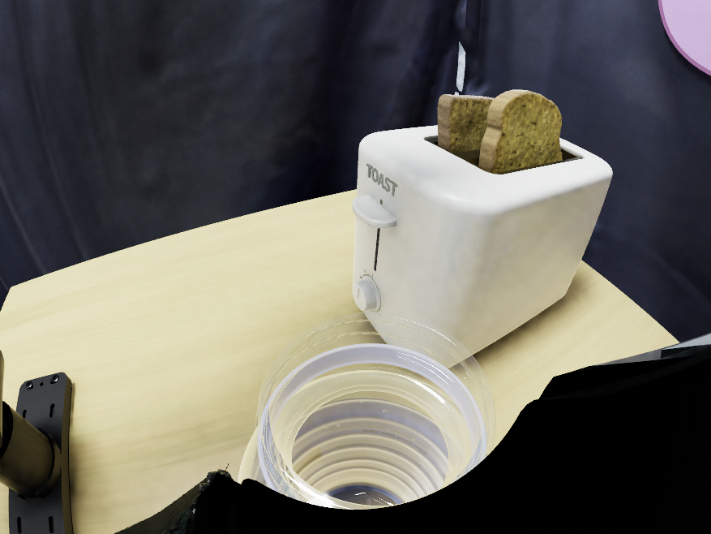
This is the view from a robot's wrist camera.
Depth estimate for the white toaster located at (443, 224), please. 191mm.
camera to the surface at (117, 406) distance pls 239mm.
Would the surface at (632, 145) be more than 800mm from the camera in this shot? Nope.
Depth reading at the surface at (46, 101)? 436mm.
Depth to the surface at (226, 179), please. 714mm.
Quick one: the surface at (598, 67) nearer the lens than the surface at (240, 195)? Yep.
